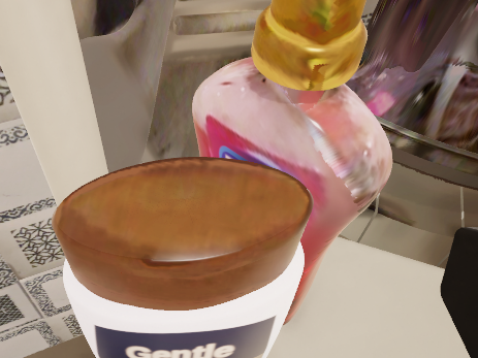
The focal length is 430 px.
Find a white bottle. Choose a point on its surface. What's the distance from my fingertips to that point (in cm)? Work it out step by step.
Where the fingertips would meet: at (197, 259), depth ≈ 7.6 cm
White bottle: at (202, 224), depth ≈ 11.1 cm
Forward = object depth - fingertip depth = 11.1 - 7.6 = 3.5 cm
Right of the fingertips ≈ 0.3 cm
Down from the fingertips ≈ -0.2 cm
Total distance = √(forward² + right² + down²) = √(3.5² + 0.3² + (-0.2)²) = 3.5 cm
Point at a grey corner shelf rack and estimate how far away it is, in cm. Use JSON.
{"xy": [421, 145], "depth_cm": 40.9}
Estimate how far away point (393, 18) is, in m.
0.418
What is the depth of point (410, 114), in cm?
44.0
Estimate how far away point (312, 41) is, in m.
0.152
